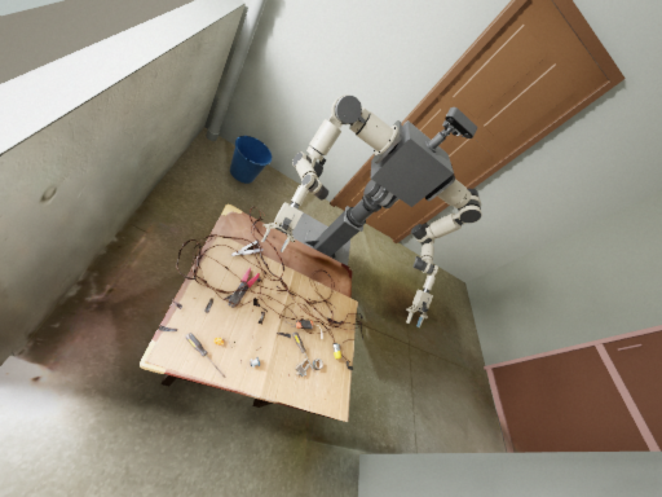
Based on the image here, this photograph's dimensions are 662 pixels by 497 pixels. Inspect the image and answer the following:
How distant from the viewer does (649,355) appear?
2.020 m

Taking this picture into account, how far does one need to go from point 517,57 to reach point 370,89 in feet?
3.059

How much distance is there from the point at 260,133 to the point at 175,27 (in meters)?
1.188

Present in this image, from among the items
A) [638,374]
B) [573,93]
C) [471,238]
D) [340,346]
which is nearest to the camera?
[340,346]

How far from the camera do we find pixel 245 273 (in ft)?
3.734

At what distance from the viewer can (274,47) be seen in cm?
187.1

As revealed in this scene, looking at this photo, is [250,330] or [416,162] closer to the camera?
[250,330]

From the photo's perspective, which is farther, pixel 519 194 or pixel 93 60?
pixel 519 194

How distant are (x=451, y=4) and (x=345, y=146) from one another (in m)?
1.093

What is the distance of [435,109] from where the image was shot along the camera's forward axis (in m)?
2.050

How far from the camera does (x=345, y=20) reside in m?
1.725

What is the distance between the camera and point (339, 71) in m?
1.943

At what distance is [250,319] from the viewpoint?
1.053m

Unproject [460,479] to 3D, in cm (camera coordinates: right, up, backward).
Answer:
(56.2, -99.9, -120.5)

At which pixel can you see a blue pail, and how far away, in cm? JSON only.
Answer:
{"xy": [256, 152], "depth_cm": 230.3}

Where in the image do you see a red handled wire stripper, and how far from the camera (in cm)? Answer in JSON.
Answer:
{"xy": [238, 294], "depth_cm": 106.8}

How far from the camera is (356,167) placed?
2.505 m

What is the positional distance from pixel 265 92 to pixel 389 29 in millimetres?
951

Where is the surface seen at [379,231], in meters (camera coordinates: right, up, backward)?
(0.532, 0.191, -3.054)
